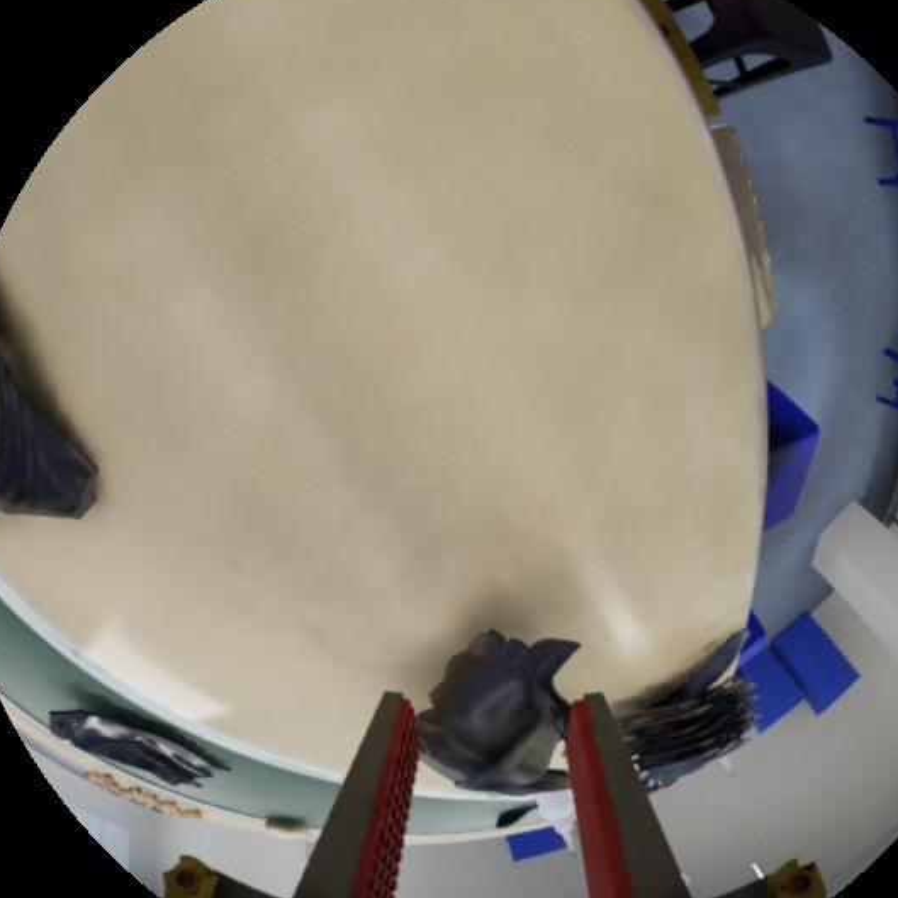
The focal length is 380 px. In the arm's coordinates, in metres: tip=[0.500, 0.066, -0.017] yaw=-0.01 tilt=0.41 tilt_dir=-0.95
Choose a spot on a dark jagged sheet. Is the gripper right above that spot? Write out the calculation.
Dark jagged sheet: at (189, 764)
Going straight down, the gripper lands at: (458, 599)
Offset right in the image ≈ -0.259 m
Offset up in the image ≈ -0.205 m
Image right, in the arm's axes = (cos(yaw), sin(yaw)) = (cos(-0.01), sin(-0.01)) = (1.000, -0.010)
Image up, in the arm's axes = (-sin(yaw), cos(yaw)) = (0.010, 1.000)
Move = offset right · image right + offset up · image up = -0.259 · (1.000, -0.010) + (-0.205) · (0.010, 1.000) = (-0.261, -0.202) m
New position = tip + move = (0.500, 0.066) + (-0.261, -0.202) = (0.239, -0.136) m
Length of the move = √((-0.261)² + (-0.202)²) = 0.330 m
Lined up (within 0.02 m)? 0.330 ≥ 0.02, so no
